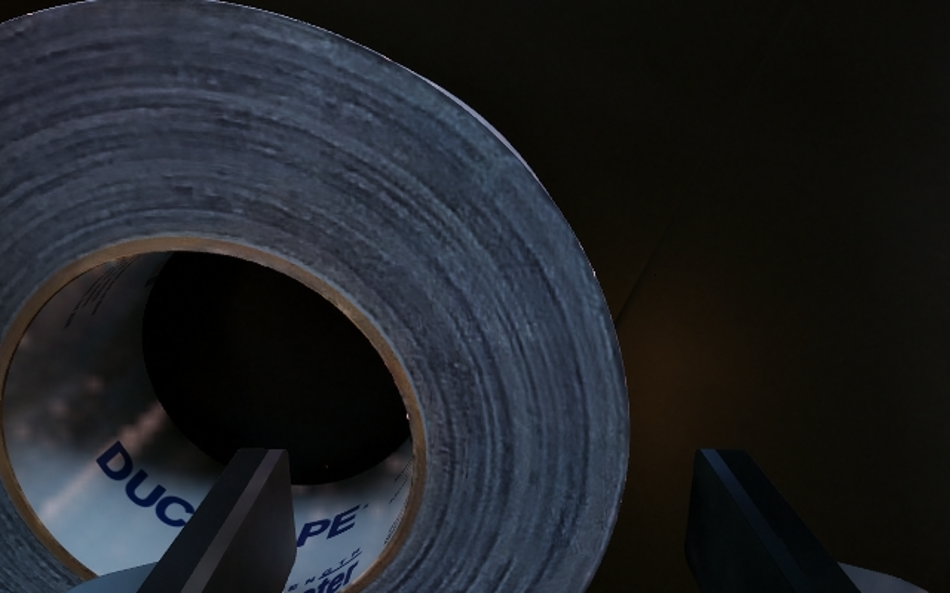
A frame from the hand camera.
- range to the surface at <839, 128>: 6 inches.
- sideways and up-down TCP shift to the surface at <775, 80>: 3 inches right / 3 inches up.
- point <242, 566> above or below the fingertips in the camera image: Below.
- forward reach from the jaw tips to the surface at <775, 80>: 2 inches.
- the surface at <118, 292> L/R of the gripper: Left.
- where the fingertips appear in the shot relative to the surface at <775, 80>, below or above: Below.
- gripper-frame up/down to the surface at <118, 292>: 1 inch up.
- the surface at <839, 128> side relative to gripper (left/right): Right.
